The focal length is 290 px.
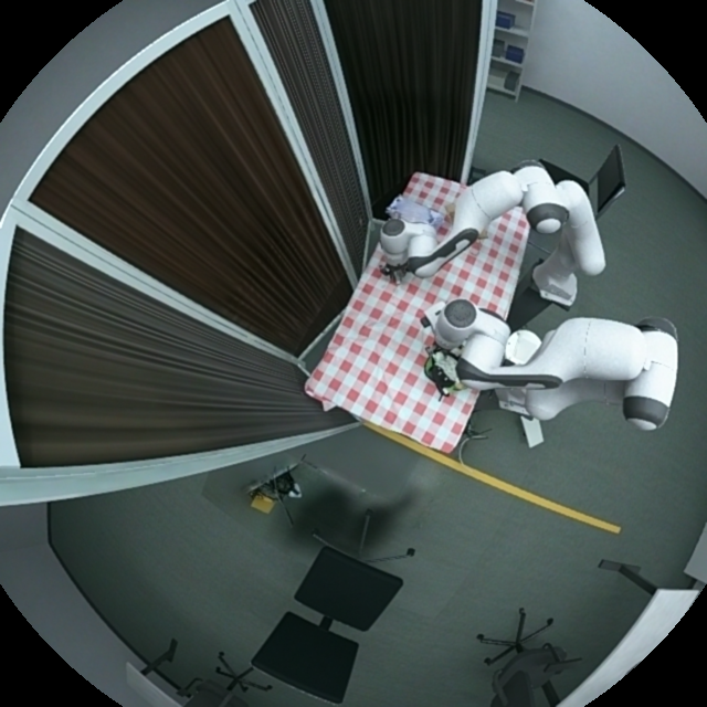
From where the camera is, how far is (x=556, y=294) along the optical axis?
99.5 cm

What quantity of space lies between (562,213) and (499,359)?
0.400 m

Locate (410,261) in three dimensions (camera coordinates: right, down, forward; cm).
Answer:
(17.0, -27.5, 82.7)

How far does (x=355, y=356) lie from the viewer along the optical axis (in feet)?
3.699

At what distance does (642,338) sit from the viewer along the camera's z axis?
31.2cm

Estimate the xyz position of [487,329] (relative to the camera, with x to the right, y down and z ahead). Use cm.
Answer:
(29.3, -5.2, 58.8)

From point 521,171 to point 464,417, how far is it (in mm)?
837

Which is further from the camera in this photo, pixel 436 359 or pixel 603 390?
pixel 436 359

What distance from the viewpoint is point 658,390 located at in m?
0.296

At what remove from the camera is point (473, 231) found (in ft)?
2.187

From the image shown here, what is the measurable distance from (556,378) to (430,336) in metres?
0.662

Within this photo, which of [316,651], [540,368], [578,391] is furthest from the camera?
[316,651]

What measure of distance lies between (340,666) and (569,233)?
1.951 m

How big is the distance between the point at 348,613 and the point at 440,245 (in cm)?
174.4

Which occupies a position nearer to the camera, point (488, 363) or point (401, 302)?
point (488, 363)

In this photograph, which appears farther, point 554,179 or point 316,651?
point 554,179

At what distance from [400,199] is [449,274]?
41.4cm

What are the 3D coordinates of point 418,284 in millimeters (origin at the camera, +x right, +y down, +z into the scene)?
(262, -280, 1139)

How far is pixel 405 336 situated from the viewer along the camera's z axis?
1.108 meters

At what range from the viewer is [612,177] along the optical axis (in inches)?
38.20

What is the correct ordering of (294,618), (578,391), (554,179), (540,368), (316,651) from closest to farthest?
(540,368) → (578,391) → (316,651) → (294,618) → (554,179)

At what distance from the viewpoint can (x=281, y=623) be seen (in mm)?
968

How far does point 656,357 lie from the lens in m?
0.310
